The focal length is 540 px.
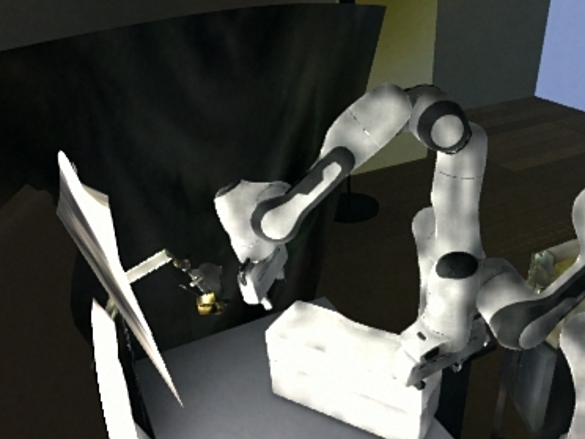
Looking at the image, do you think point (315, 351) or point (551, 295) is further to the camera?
point (315, 351)

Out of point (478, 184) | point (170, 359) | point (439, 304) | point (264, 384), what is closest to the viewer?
point (439, 304)

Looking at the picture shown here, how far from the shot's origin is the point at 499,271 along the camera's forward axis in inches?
35.61

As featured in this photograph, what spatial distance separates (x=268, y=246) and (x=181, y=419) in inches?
18.99

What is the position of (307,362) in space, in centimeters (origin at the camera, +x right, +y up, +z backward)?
(3.6, -33.4, -124.6)

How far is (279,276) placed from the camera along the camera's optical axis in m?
1.354

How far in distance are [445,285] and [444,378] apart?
0.658m

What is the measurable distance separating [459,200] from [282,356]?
0.554m

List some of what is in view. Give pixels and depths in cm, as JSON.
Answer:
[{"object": "white box", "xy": [367, 417], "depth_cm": 122.0}]

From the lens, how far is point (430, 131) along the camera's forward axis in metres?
1.065

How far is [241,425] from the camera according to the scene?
1291mm

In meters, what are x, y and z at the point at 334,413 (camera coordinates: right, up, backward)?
(0.101, -0.466, -1.277)

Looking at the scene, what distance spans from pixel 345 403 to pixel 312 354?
144mm

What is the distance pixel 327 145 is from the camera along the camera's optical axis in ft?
3.663

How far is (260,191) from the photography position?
120.4 cm

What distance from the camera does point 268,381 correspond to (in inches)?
55.58

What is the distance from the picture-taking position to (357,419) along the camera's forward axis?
48.83 inches
